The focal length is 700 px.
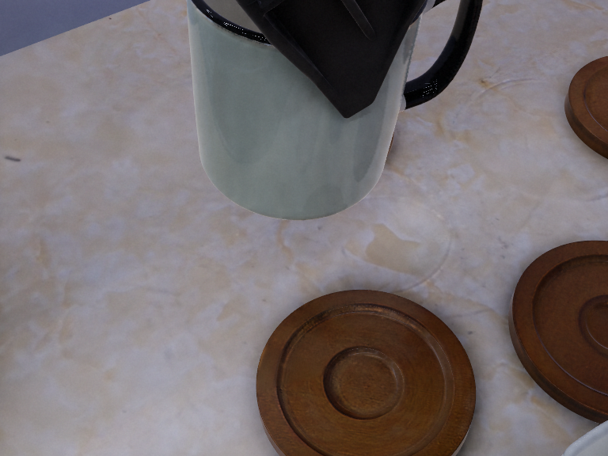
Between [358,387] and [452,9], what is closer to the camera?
[358,387]

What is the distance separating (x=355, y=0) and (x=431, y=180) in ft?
0.846

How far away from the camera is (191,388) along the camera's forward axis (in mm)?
370

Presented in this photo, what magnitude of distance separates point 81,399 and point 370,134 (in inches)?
8.37

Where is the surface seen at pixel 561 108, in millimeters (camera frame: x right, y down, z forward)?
(182, -84, 494)

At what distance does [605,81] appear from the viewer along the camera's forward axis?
497 millimetres

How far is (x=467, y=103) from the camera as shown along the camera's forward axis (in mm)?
501

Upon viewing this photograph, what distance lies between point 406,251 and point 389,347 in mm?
73

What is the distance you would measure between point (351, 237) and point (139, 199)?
14.0cm

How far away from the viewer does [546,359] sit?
14.16 inches

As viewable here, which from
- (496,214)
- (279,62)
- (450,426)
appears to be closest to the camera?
(279,62)

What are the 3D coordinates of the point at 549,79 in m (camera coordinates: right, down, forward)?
(0.180, -0.109, 0.514)

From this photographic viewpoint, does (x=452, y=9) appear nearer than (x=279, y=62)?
No

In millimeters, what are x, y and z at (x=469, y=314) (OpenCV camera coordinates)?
(92, 49, 392)

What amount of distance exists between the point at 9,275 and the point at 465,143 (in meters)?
0.305

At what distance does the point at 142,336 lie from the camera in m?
0.391

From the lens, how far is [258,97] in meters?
0.250

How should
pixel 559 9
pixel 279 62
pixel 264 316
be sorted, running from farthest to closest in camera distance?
1. pixel 559 9
2. pixel 264 316
3. pixel 279 62

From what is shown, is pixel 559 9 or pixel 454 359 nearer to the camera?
pixel 454 359

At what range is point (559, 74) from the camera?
0.517 m

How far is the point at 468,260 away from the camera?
0.415m

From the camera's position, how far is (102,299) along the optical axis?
40.7 centimetres

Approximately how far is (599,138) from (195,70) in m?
0.301
